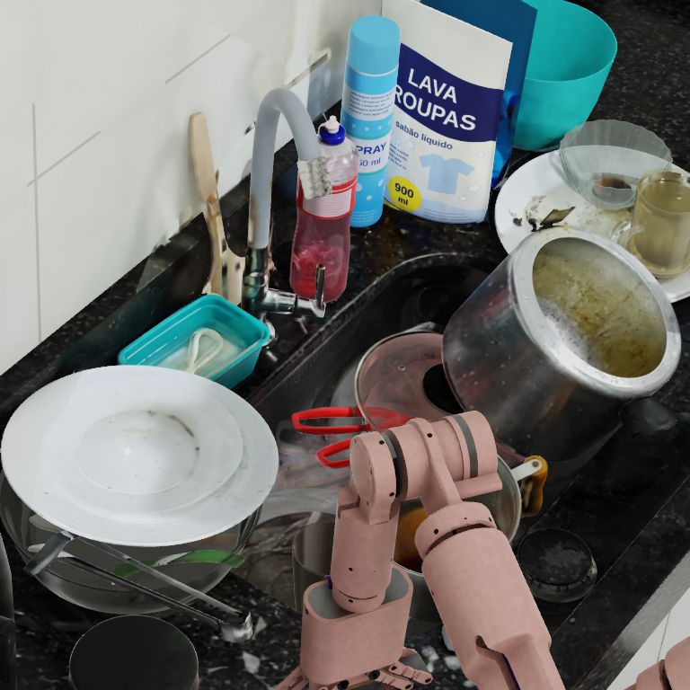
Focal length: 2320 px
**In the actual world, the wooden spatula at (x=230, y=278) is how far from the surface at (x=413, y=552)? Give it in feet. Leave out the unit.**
1.2

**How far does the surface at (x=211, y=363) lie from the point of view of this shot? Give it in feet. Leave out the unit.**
7.6

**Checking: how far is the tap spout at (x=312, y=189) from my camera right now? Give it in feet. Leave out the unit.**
6.8

